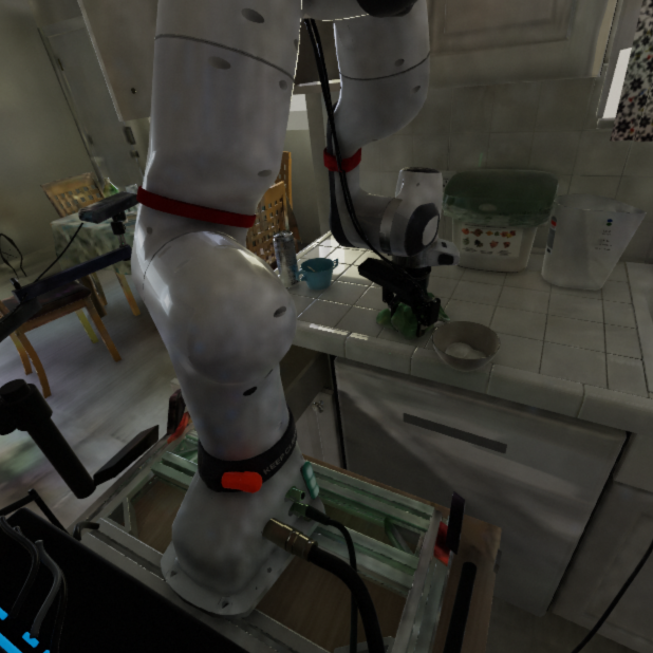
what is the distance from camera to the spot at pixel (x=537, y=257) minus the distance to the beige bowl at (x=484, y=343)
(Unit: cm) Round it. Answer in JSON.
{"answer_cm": 36}
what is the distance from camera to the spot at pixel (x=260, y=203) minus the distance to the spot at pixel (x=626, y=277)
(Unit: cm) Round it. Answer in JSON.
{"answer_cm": 110}
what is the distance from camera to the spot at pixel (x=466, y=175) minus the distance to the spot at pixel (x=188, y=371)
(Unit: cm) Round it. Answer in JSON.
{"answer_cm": 75}
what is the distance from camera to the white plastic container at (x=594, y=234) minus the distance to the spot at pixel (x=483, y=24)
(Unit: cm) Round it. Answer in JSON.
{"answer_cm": 17}
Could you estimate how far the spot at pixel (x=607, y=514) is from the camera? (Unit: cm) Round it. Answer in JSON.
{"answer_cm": 81}
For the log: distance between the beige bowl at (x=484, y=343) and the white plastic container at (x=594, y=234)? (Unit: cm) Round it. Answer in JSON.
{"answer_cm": 40}
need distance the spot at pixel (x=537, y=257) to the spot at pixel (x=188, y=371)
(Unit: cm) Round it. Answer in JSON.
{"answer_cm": 113}
